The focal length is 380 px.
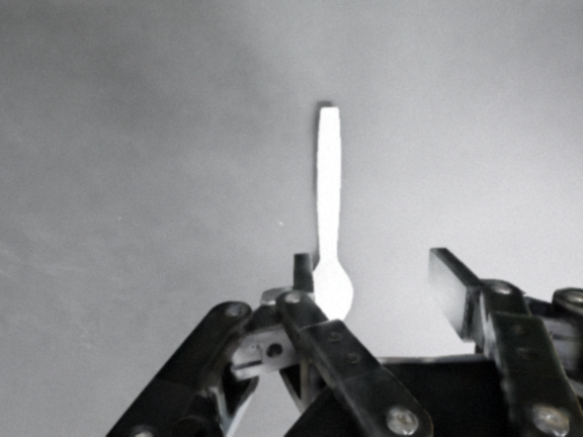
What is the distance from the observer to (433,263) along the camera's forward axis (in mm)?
158

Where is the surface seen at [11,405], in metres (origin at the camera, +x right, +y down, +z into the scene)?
(-0.206, 0.138, 0.276)

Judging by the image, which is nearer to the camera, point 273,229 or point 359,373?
point 359,373

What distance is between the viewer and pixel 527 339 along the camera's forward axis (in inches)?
3.47

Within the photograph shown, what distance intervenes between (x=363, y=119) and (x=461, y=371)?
149 millimetres

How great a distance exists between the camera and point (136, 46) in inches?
7.46

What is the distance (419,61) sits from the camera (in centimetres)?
19.7

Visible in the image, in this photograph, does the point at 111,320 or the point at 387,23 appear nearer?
the point at 387,23

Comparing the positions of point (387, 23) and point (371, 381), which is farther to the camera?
point (387, 23)

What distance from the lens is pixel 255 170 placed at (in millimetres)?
216

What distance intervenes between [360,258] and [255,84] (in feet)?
0.396

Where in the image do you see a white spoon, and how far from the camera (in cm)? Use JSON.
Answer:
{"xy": [336, 284], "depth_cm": 23.2}

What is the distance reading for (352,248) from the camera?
0.776 feet

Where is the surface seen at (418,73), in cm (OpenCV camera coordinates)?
(6.6, -7.5, 20.0)

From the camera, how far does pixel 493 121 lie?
21.0cm

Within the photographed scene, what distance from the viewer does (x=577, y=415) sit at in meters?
0.068

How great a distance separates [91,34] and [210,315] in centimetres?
16.0

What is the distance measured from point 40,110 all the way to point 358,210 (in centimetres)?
18.3
